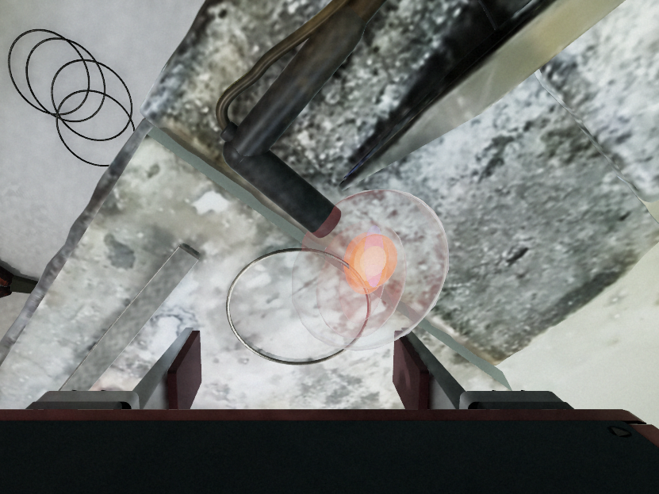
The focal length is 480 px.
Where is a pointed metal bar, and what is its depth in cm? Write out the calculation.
Position in the image: (431, 117)
Opposite edges: (457, 62), (492, 106)
Span in pixels = sqrt((492 - 457)**2 + (106 - 62)**2) = 56 px
Physical span ~ 1.9 cm
Distance from the camera = focal length * physical span / span in pixels = 480 * 1.9 / 56 = 16.3 cm
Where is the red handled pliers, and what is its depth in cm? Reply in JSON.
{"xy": [25, 283], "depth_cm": 43.3}
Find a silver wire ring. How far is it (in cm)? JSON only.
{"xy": [274, 361], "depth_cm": 21.9}
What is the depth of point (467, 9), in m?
0.155
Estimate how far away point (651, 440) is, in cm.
10.1
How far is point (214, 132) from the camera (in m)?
0.176
